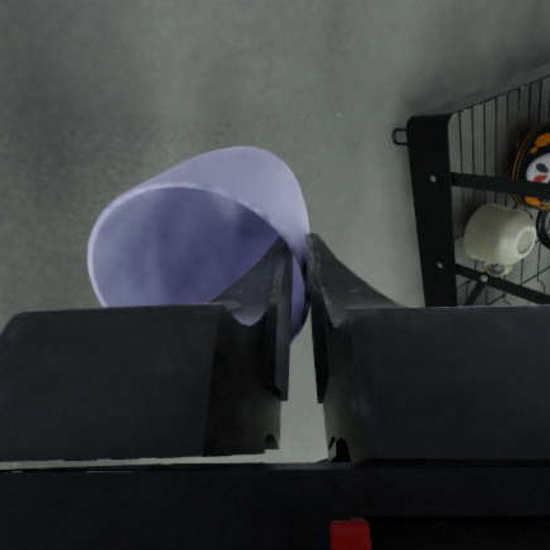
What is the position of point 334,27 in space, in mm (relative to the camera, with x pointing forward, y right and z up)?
(315, 52, 214)

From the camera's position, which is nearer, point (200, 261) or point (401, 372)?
point (401, 372)

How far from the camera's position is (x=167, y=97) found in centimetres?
28.3

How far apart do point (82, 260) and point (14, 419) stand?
11.70 inches

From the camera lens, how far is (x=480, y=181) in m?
0.299

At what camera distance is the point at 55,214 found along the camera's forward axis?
11.00 inches

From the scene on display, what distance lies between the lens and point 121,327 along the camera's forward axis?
0.111ft

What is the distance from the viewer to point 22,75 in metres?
0.248

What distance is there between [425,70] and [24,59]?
1.125 ft

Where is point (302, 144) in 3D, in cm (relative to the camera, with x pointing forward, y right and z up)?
(33.7, 2.6, 12.1)

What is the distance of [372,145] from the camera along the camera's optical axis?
1.201 feet

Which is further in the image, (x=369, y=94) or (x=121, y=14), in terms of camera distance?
(x=369, y=94)

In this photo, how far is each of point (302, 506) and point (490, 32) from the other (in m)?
0.502

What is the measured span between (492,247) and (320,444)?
33.0cm

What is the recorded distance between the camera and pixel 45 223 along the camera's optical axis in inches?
10.97

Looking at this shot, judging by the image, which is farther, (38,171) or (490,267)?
(490,267)

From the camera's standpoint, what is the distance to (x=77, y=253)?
29.3 centimetres

